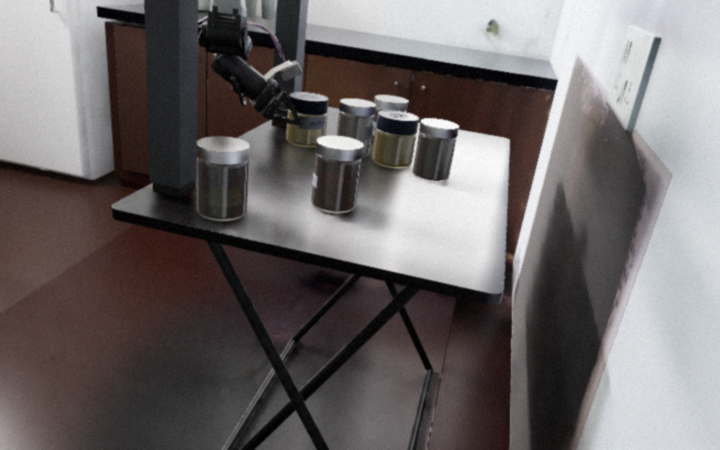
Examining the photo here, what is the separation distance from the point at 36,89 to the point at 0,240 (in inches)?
31.24

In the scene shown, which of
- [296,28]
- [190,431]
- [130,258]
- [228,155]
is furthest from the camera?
[130,258]

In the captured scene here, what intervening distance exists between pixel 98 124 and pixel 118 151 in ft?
0.534

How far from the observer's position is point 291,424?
5.070 ft

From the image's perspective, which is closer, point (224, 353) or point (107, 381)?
point (107, 381)

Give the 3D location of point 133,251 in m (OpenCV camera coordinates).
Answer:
(-0.894, 0.105, 2.277)

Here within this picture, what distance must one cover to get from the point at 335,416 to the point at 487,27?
1929 mm

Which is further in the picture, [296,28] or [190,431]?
[190,431]

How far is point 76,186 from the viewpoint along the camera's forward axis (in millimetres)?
2781

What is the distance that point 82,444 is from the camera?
1412 millimetres

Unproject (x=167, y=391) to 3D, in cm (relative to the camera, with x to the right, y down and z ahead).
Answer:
(-53.6, 46.3, 160.6)

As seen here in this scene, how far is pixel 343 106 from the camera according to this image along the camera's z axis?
123.0cm

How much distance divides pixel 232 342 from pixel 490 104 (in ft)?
4.327

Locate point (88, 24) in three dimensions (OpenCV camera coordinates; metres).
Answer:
(-1.214, -0.896, 2.581)

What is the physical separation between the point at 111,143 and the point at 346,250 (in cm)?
244.3

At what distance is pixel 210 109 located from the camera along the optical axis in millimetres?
2558

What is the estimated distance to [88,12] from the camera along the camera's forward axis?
8.419 feet

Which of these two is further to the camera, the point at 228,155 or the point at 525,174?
the point at 525,174

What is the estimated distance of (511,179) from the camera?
2.350 meters

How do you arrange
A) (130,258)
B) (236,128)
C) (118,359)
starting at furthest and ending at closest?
(236,128) > (130,258) > (118,359)

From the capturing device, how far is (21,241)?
7.404 ft

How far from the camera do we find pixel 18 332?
1.765 meters

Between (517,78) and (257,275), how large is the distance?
4.084ft
